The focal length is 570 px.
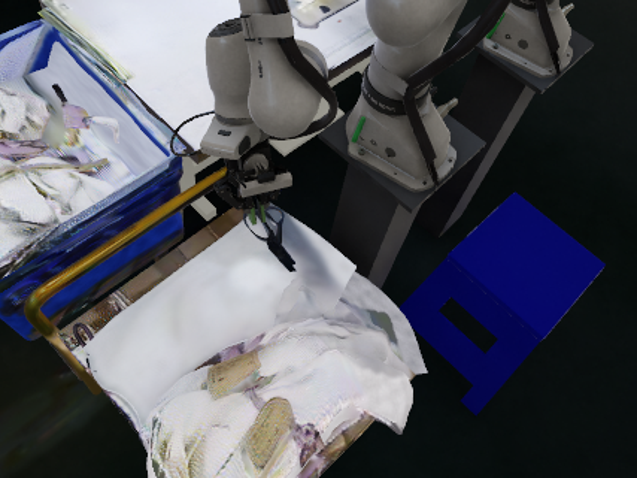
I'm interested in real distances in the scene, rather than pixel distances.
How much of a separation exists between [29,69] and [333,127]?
65.6cm

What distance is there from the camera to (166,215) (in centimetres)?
109.6

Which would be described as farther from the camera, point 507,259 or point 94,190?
point 507,259

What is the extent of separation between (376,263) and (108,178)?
0.636 metres

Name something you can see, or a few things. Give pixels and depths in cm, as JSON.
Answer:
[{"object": "blue plastic bin", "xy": [0, 290], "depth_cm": 92.8}, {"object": "fabric bundles", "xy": [187, 435], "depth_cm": 94.7}, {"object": "trolley", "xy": [117, 244], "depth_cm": 104.8}]

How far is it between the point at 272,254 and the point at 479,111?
668 millimetres

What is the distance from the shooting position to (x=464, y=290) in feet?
4.537

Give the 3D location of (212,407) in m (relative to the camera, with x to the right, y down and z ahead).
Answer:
(-0.178, 0.283, 0.972)

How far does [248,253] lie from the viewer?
1206 millimetres

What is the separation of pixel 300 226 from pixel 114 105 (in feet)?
1.476

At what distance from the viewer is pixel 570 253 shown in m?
1.392

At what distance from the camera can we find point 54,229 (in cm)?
93.9

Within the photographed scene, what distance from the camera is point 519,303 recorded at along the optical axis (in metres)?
1.304

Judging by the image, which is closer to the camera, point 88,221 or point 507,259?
point 88,221

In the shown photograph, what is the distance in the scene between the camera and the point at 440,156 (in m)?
1.050

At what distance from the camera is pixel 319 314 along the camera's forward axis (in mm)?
1150

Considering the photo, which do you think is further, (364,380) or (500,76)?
(500,76)

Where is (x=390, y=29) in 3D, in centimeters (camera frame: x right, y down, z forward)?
(9.7, -28.4, 77.7)
